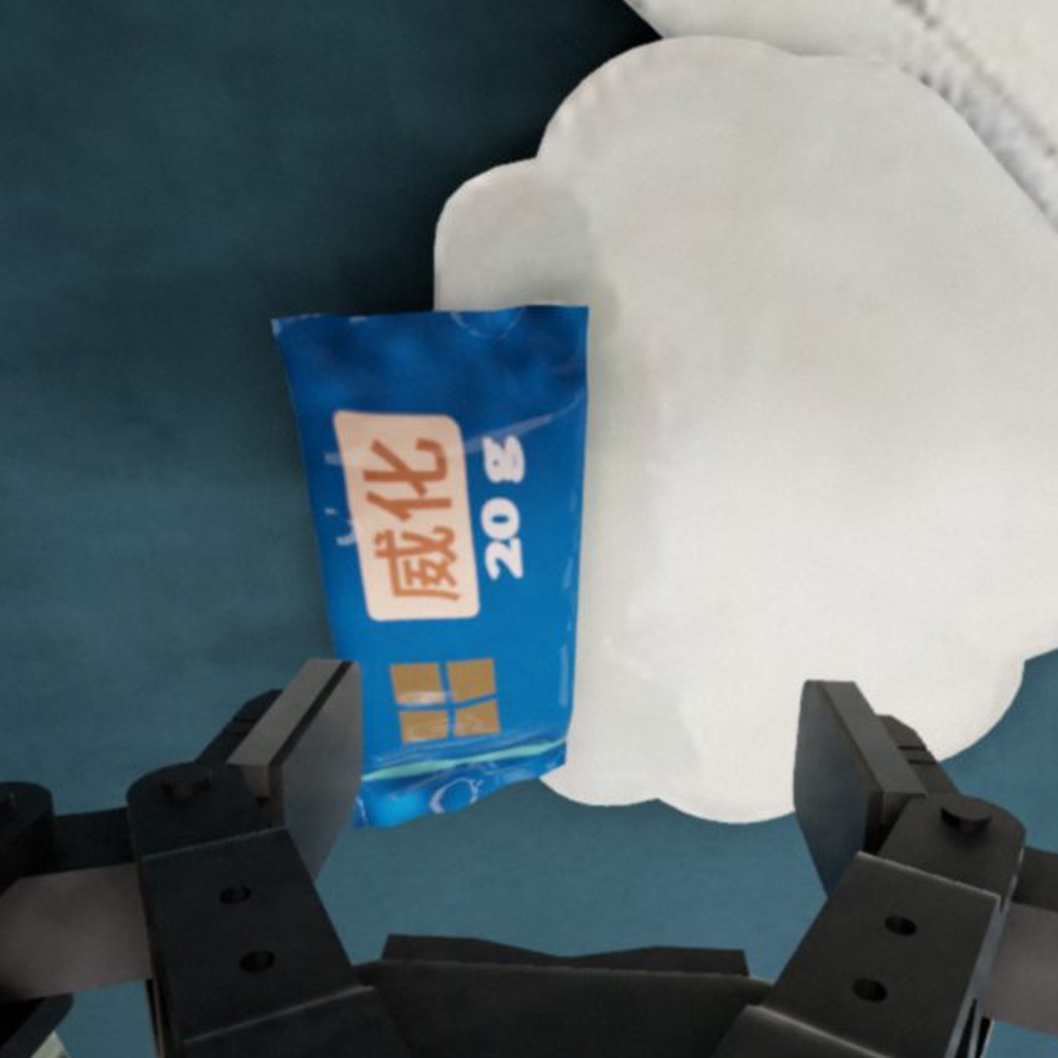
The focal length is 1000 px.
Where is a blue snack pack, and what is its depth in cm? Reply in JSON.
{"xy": [467, 696], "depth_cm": 20.7}
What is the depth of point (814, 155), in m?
0.170
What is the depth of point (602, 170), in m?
0.171
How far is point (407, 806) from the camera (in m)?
0.226
